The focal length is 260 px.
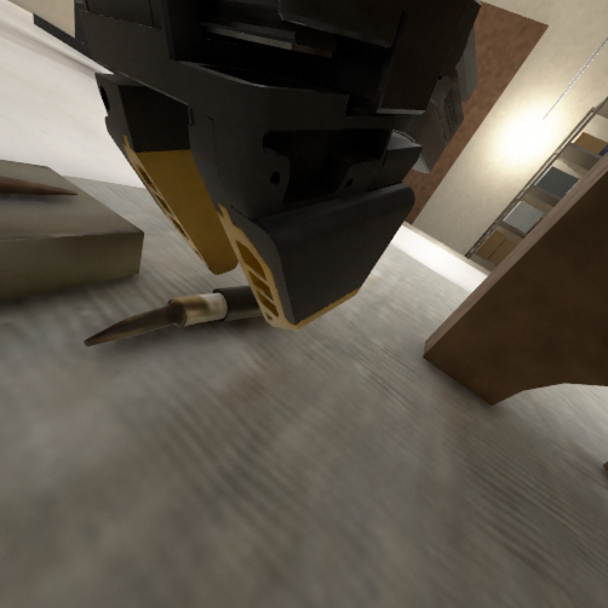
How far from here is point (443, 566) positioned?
0.076 m

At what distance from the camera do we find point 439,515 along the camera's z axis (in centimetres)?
9.2

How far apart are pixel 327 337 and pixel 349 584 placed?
0.120 meters

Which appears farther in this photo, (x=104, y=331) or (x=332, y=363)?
(x=332, y=363)

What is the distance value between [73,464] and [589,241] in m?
0.253

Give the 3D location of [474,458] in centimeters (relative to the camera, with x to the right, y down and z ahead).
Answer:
(9.3, 8.7, 13.2)

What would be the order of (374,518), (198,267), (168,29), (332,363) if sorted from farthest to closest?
(198,267), (332,363), (374,518), (168,29)

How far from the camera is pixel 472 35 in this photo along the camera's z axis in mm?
99

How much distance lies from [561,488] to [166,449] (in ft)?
0.733

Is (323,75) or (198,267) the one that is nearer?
(323,75)

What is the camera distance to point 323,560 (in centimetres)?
6.3

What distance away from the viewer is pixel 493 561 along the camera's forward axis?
86 millimetres

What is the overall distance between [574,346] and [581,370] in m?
0.017

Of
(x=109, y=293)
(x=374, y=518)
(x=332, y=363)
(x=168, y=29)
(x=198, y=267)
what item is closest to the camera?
(x=168, y=29)

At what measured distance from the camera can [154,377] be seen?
88 mm

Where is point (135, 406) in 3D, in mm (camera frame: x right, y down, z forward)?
(-55, 34, 76)

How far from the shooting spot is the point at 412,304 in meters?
0.339

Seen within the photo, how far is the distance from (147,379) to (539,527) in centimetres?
18.8

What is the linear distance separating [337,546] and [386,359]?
128 millimetres

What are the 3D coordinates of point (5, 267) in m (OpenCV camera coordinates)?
(-0.096, -0.010, 0.081)

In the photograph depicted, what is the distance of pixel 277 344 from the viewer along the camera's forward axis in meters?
0.137

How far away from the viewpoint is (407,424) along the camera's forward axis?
13.1 centimetres

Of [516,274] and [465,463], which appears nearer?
[465,463]
